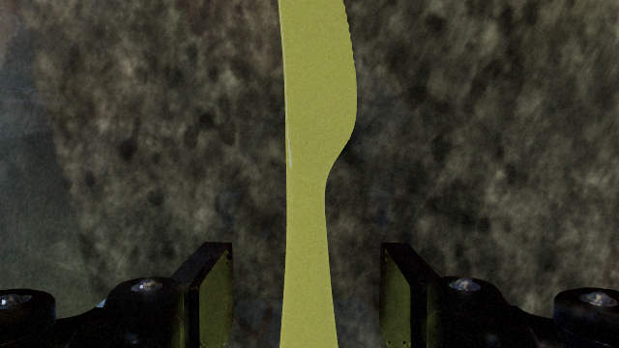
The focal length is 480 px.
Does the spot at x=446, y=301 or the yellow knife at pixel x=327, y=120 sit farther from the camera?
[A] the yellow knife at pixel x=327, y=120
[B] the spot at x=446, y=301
[A] the yellow knife at pixel x=327, y=120

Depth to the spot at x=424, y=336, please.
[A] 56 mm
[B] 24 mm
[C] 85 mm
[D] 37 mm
[C] 85 mm

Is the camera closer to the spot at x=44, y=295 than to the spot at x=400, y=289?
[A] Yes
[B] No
[A] Yes

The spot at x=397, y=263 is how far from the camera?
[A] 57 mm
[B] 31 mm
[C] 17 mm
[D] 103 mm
[D] 103 mm

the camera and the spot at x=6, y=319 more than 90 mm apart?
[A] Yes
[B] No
[B] No

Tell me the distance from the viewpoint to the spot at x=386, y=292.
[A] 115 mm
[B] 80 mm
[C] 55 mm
[A] 115 mm

